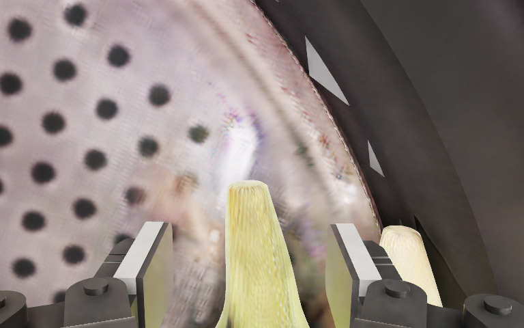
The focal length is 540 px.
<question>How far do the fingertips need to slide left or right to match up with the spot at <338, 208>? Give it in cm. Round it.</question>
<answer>Right: 3 cm.</answer>
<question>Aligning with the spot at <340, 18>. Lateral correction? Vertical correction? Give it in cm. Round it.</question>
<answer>Right: 2 cm; up: 7 cm.</answer>
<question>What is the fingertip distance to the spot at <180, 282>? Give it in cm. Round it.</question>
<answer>4 cm.</answer>
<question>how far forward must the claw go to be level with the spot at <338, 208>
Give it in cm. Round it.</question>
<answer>3 cm.</answer>
